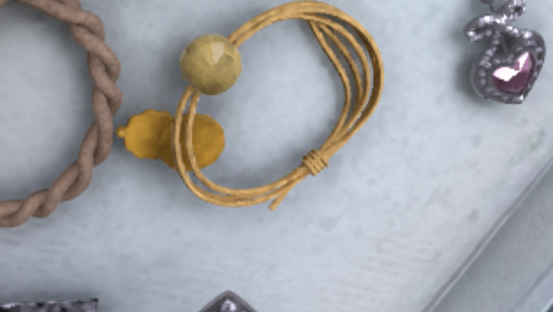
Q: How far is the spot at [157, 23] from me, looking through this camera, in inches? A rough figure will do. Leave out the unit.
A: 5
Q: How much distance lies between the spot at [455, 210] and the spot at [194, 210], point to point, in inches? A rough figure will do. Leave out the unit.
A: 3
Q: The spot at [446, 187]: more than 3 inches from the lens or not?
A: yes
